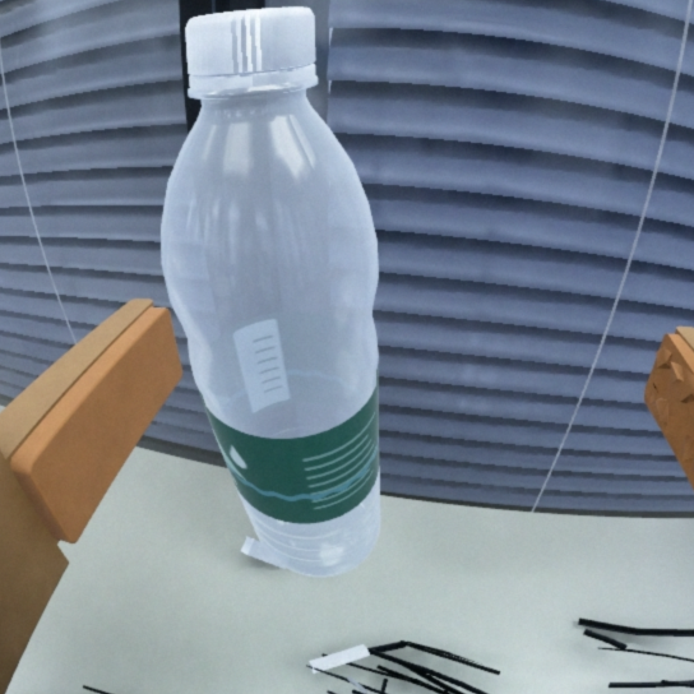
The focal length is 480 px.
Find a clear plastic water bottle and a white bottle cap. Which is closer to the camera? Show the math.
Clear plastic water bottle: at (295, 391), depth ≈ 12.6 cm
White bottle cap: at (228, 54), depth ≈ 8.5 cm
Comparison: 8.5 < 12.6
Closer to the camera: white bottle cap
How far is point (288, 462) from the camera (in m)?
0.14
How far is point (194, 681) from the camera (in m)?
0.16
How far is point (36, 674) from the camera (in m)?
0.14
